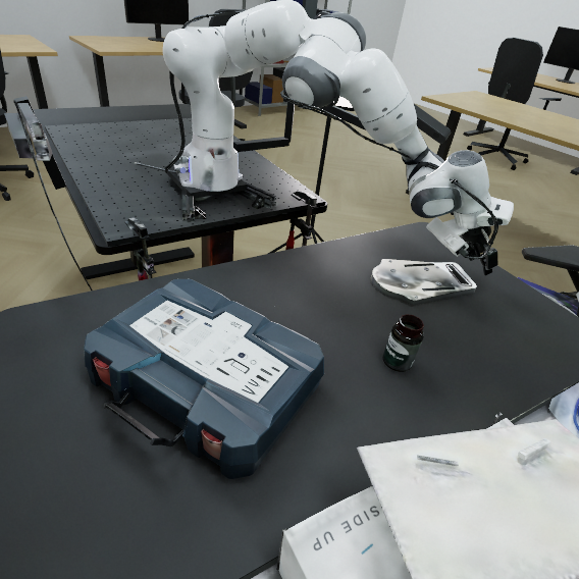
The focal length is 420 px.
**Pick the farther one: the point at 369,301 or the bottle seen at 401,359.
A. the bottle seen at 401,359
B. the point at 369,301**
B

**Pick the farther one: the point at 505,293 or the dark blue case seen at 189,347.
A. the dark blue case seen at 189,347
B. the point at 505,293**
B

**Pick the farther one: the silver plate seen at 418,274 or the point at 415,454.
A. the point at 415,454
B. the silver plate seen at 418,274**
B

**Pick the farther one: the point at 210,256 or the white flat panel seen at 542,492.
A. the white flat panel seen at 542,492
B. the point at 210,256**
B

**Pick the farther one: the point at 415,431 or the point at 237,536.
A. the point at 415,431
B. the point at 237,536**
A

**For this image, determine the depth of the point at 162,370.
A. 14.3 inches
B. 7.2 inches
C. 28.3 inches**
C

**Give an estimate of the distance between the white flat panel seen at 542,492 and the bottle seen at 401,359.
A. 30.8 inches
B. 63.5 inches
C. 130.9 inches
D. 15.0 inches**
D

